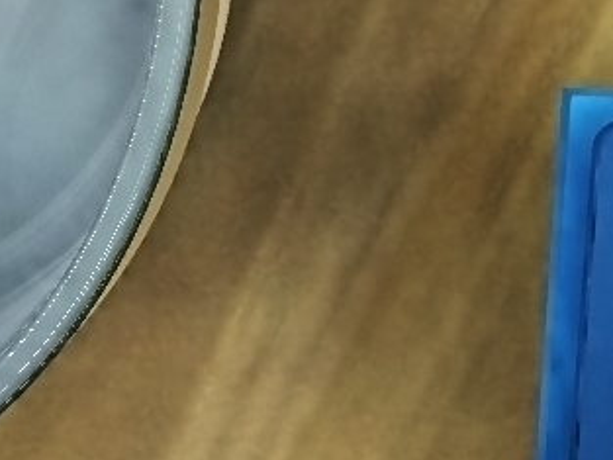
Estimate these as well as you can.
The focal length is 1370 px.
Prompt: Say whether the surface at (x=549, y=92) is located less than 22 centimetres from the camera that shot this. (yes/no)
Response: Yes

Prompt: How far does the surface at (x=549, y=92) sit from the surface at (x=26, y=59)? Tell me briefly.
Response: Around 7 centimetres.

Prompt: Camera-to-surface at (x=471, y=171) range? Tell me briefly.
Response: Roughly 18 centimetres.

